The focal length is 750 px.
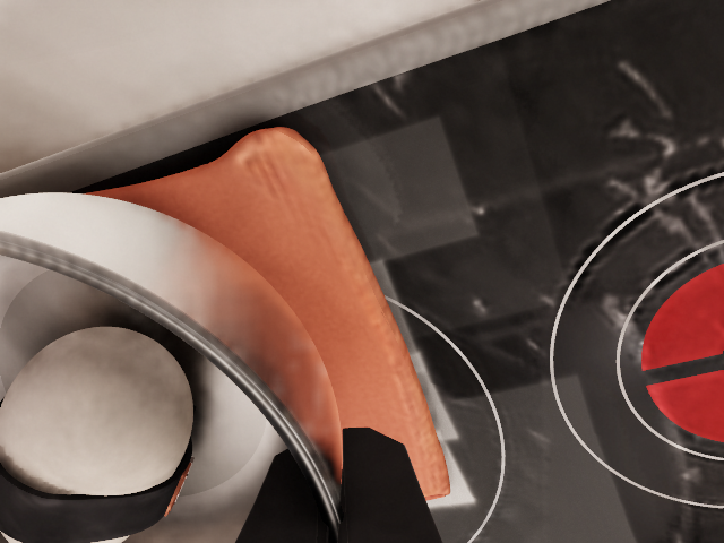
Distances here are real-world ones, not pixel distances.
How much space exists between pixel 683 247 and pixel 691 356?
0.028 metres

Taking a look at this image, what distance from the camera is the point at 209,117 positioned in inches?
6.31

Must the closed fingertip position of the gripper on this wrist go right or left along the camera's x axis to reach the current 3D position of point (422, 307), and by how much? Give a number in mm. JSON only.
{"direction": "right", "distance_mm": 19}

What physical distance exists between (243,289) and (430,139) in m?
0.052

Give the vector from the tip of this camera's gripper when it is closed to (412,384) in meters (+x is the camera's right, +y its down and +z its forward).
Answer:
(0.016, -0.014, 0.037)

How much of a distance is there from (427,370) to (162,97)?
0.088 metres

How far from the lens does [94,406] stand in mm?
141

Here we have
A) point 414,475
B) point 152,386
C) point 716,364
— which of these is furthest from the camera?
point 716,364

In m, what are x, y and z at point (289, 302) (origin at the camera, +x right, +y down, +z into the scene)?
(-0.017, 0.007, 0.172)

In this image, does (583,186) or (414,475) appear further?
(583,186)

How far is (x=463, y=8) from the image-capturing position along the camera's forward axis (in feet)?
0.481

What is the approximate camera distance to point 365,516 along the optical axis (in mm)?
117

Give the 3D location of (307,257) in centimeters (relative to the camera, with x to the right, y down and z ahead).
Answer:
(-1.2, -0.3, 16.5)

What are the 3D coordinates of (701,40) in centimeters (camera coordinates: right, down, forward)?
(6.4, -4.3, 14.1)

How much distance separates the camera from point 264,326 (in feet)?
0.424

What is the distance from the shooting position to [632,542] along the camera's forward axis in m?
0.199

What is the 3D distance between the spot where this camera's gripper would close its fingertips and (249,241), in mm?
56

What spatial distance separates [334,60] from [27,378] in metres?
0.086

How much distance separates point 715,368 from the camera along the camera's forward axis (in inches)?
6.77

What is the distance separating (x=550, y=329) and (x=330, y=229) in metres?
0.056

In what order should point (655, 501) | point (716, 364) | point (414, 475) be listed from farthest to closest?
1. point (655, 501)
2. point (716, 364)
3. point (414, 475)

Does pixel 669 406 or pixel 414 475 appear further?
pixel 669 406

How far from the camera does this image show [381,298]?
17.0 cm

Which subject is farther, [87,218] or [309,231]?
[309,231]

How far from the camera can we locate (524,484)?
0.195 metres

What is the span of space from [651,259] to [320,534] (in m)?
0.094

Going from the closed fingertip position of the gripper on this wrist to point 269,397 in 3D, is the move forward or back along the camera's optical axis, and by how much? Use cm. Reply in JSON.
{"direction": "back", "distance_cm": 3.2}
